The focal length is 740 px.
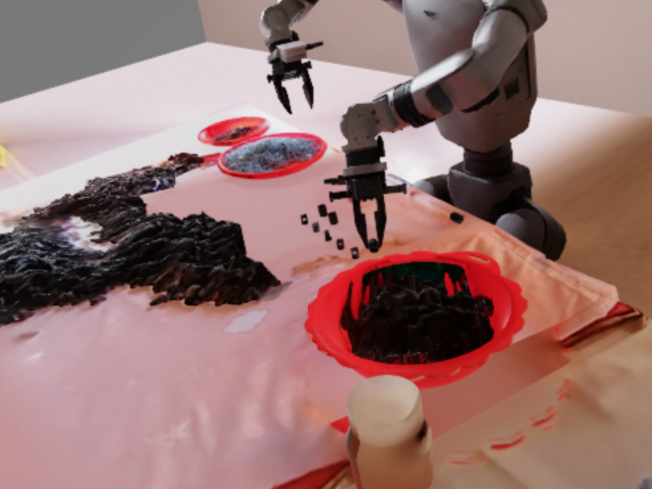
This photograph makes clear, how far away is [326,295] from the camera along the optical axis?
0.920 meters

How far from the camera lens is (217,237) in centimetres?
117.2

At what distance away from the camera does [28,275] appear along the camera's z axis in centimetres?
117.2

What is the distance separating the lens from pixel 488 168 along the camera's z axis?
51.04 inches

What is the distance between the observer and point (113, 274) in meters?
1.163

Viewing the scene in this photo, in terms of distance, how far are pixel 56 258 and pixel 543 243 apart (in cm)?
82.2

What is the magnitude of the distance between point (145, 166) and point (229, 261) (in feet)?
1.854

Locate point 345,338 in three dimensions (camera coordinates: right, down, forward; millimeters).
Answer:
(25, 116, 917)

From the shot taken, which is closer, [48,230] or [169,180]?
[48,230]

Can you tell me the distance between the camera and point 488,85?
925 millimetres

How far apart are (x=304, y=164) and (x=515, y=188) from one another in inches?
16.01

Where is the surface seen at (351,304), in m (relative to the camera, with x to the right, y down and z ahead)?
(0.033, 0.077, 0.949)

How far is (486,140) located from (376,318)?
465 millimetres

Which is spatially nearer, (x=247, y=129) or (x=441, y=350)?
(x=441, y=350)

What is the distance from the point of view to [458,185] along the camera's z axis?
134.0 cm

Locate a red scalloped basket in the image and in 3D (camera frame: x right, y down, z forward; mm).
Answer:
(327, 332), at (2, 103, 866)

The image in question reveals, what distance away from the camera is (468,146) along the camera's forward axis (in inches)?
50.09

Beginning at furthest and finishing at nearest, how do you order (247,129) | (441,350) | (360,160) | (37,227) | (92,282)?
(247,129), (37,227), (92,282), (360,160), (441,350)
